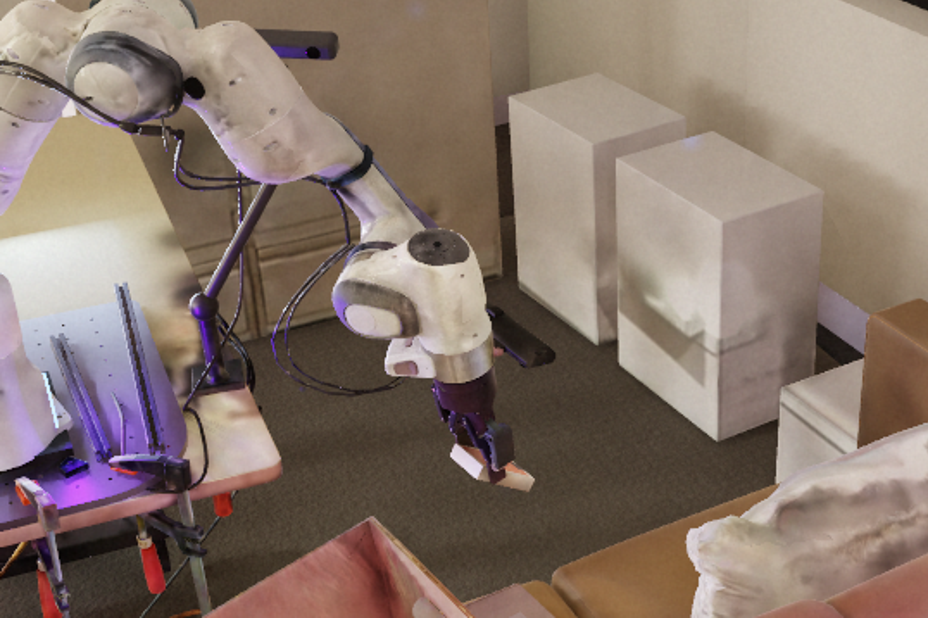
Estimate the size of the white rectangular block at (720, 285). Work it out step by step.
Real span ≈ 66.0 cm
Endpoints: (720, 134), (720, 440)
Span in pixels = 440 − 134 = 306 px
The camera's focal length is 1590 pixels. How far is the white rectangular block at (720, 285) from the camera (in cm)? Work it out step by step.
Depth = focal length × real span / span in pixels = 1590 × 66.0 / 306 = 342.9 cm
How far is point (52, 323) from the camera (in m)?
2.300
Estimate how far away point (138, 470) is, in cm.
197.1
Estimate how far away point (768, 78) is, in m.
3.737
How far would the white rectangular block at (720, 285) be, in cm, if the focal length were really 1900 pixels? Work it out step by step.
Depth = focal length × real span / span in pixels = 1900 × 66.0 / 306 = 409.8 cm
